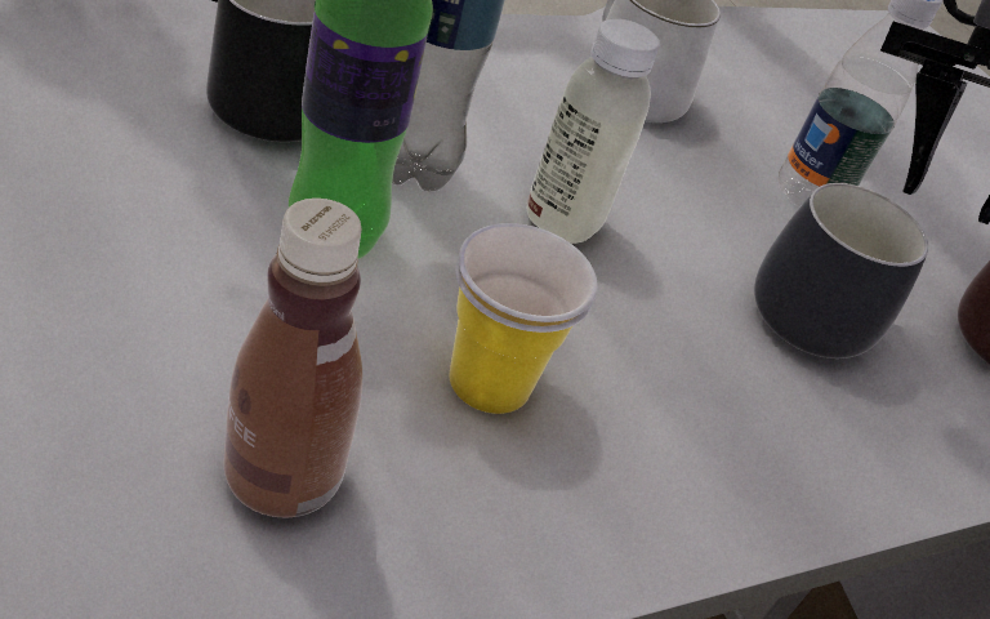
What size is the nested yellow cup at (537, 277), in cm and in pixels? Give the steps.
Real size ≈ 7.4 cm
Edges: (459, 252), (595, 297)
Size in pixels = sqrt((595 - 459)^2 + (297 - 252)^2) = 143 px
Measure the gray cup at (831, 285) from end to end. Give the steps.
Real size ≈ 11.5 cm
Edges: (795, 346), (884, 197)
Size in pixels = sqrt((884 - 795)^2 + (346 - 197)^2) = 174 px
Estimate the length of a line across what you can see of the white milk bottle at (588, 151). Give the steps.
Real size ≈ 5.6 cm
Edges: (547, 136), (626, 166)
Size in pixels = sqrt((626 - 547)^2 + (166 - 136)^2) = 85 px
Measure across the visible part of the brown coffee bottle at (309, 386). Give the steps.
Real size ≈ 5.7 cm
Edges: (232, 376), (362, 393)
Size in pixels = sqrt((362 - 232)^2 + (393 - 376)^2) = 131 px
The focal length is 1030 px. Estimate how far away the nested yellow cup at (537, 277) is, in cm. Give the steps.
Distance = focal length * real size / size in pixels = 1030 * 7.4 / 143 = 53.3 cm
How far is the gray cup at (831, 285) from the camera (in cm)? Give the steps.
Distance = focal length * real size / size in pixels = 1030 * 11.5 / 174 = 68.1 cm
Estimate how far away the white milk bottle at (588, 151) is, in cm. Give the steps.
Distance = focal length * real size / size in pixels = 1030 * 5.6 / 85 = 67.9 cm
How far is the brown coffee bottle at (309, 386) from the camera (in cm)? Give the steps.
Distance = focal length * real size / size in pixels = 1030 * 5.7 / 131 = 44.8 cm
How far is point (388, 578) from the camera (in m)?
0.484
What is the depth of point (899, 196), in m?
0.852
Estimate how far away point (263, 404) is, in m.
0.437
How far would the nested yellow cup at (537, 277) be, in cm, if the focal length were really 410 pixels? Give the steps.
Distance = focal length * real size / size in pixels = 410 * 7.4 / 143 = 21.2 cm
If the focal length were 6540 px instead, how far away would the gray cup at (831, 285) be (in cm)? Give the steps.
Distance = focal length * real size / size in pixels = 6540 * 11.5 / 174 = 432.2 cm
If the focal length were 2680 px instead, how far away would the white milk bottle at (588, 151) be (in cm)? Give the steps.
Distance = focal length * real size / size in pixels = 2680 * 5.6 / 85 = 176.6 cm
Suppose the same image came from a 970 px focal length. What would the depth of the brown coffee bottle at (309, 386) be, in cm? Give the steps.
Distance = focal length * real size / size in pixels = 970 * 5.7 / 131 = 42.2 cm
